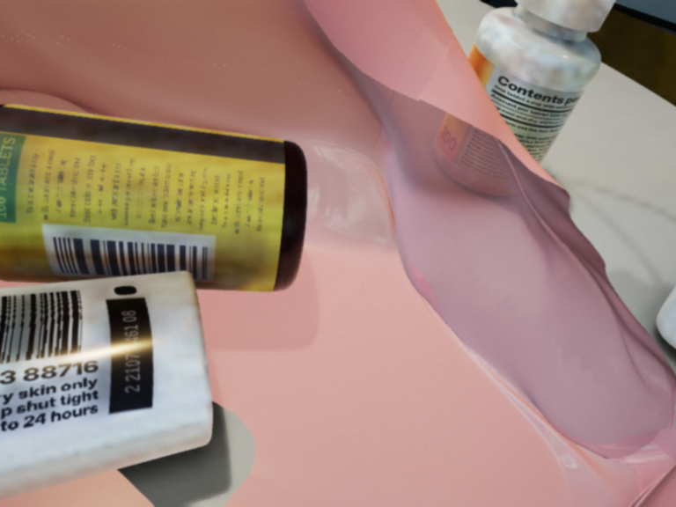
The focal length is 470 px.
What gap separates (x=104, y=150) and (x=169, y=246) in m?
0.03

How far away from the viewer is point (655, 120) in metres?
0.36

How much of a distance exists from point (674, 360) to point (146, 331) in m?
0.19

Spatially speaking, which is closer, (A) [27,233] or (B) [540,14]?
(A) [27,233]

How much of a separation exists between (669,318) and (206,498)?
175mm

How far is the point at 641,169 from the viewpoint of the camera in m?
0.29

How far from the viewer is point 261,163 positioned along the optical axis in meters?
0.13

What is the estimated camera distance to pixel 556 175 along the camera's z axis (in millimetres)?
262

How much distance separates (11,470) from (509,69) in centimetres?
20.2

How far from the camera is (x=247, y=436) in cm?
13.0

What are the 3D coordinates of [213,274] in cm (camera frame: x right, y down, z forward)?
(-3.4, 0.6, 13.2)

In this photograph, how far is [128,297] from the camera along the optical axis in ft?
0.38

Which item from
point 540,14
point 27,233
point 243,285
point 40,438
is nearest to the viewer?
point 40,438

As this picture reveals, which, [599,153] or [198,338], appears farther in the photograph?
[599,153]

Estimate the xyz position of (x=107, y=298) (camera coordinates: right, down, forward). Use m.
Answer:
(-0.053, 0.011, 0.114)

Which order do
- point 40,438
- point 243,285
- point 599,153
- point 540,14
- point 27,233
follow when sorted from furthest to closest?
point 599,153 > point 540,14 > point 243,285 > point 27,233 > point 40,438

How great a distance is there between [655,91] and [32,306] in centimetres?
153.5

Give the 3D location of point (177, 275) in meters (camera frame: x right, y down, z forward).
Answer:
(-0.041, 0.006, 0.126)

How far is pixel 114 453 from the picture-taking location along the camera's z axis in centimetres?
10.1

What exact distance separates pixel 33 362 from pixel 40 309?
1.4 centimetres

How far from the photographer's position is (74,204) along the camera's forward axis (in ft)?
0.39

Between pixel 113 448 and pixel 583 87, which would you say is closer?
pixel 113 448

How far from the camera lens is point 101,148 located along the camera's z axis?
0.12 metres
